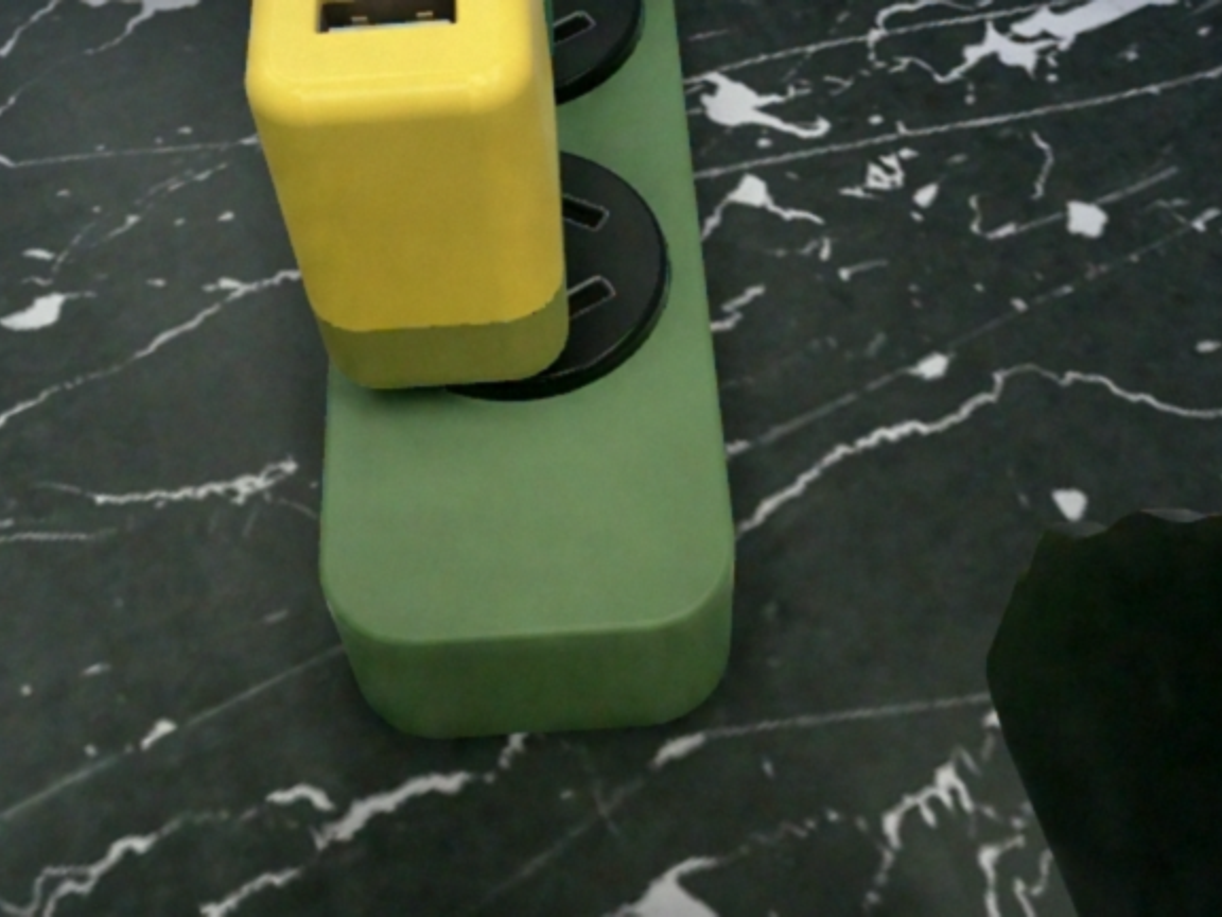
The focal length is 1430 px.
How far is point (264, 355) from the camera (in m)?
0.202
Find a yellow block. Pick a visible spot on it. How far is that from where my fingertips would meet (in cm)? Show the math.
Where the fingertips would meet: at (506, 530), depth ≈ 9.7 cm
Yellow block: at (452, 253), depth ≈ 13.9 cm
Forward = object depth − fingertip depth = 13.9 − 9.7 = 4.2 cm
Right of the fingertips ≈ -0.8 cm
Down from the fingertips ≈ -2.5 cm
Distance = √(forward² + right² + down²) = √(4.2² + (-0.8)² + (-2.5)²) = 5.0 cm
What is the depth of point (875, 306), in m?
0.204
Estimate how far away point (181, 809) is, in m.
0.169
